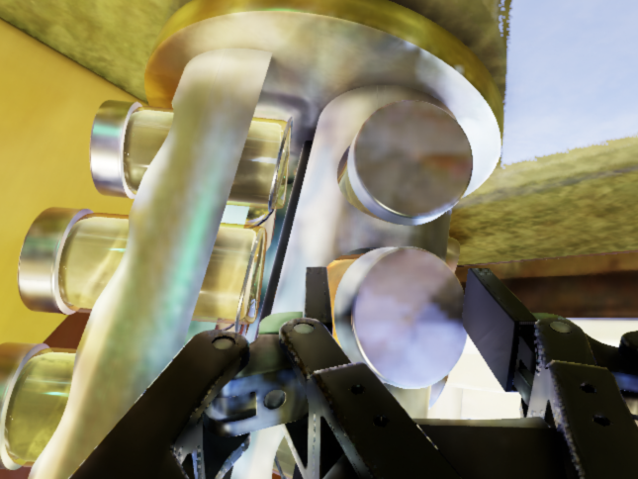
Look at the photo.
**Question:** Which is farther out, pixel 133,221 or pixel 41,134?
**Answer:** Pixel 41,134, it's more distant.

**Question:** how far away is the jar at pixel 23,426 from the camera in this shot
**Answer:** That's 17.0 centimeters.

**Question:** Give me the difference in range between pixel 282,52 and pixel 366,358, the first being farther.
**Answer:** Pixel 282,52 is 5.2 centimeters farther back.

